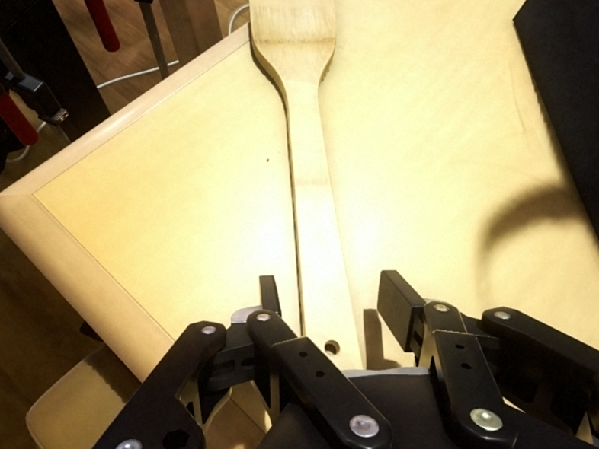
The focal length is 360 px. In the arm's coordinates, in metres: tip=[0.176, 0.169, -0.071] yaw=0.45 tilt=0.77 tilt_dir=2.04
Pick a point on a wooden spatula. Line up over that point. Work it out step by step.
Wooden spatula: pixel (278, 44)
Spot straight below the gripper: (322, 295)
Error right in the picture: about -0.013 m
Error up in the picture: about 0.178 m
Picture right, in the arm's axes = (cos(yaw), sin(yaw)) = (cos(0.45), sin(0.45)) = (0.900, 0.435)
Picture up, in the arm's axes = (-sin(yaw), cos(yaw)) = (-0.435, 0.900)
Move = error right * picture right + error up * picture up = -0.013 * (0.900, 0.435) + 0.178 * (-0.435, 0.900) = (-0.089, 0.155) m
Target = tip + move = (0.176, 0.169) + (-0.089, 0.155) = (0.087, 0.324) m
Length of the move = sqrt((-0.089)^2 + 0.155^2) = 0.179 m
Already lined up (within 0.02 m)? 0.179 >= 0.02, so no
